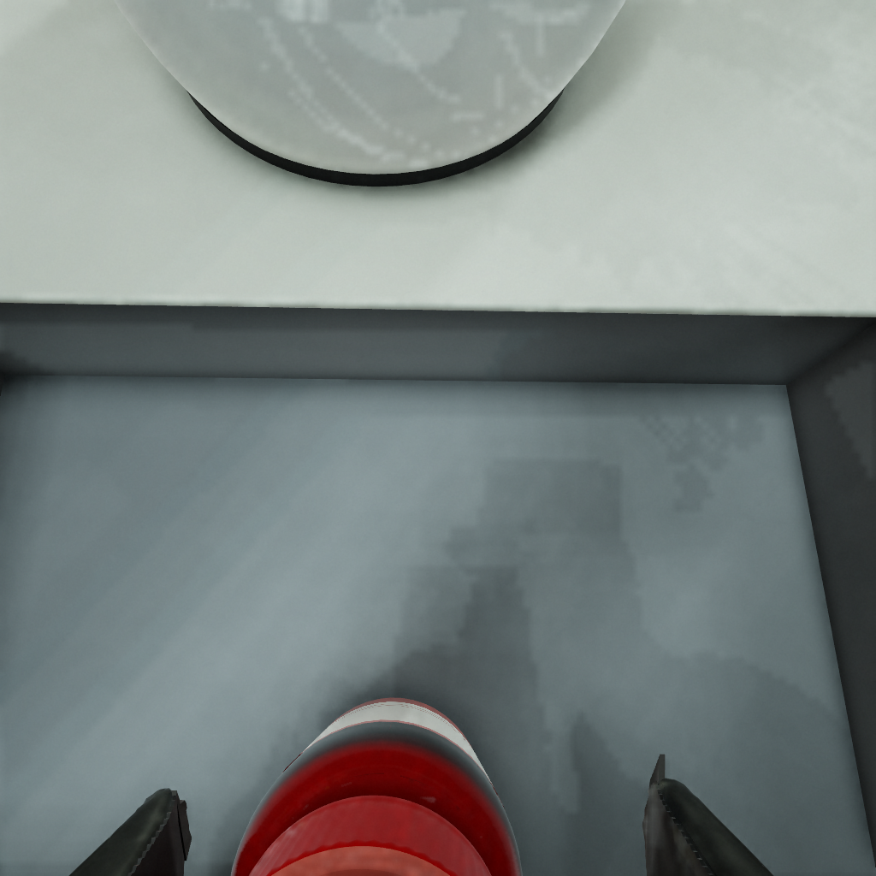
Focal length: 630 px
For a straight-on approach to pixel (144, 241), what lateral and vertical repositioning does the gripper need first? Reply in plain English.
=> Lining up the fingers on pixel (144, 241) means moving them 5 cm to the left and 8 cm up.
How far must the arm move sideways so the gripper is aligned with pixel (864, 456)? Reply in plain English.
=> With respect to the gripper tips, the lateral displacement of pixel (864, 456) is 11 cm to the right.
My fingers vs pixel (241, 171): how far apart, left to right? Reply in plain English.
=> To be in line with pixel (241, 171), the fingertips should slide 4 cm to the left.
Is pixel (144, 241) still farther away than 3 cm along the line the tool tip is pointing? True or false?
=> True.
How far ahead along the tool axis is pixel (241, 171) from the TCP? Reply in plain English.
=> The along-axis distance from the fingertips to pixel (241, 171) works out to 7 cm.
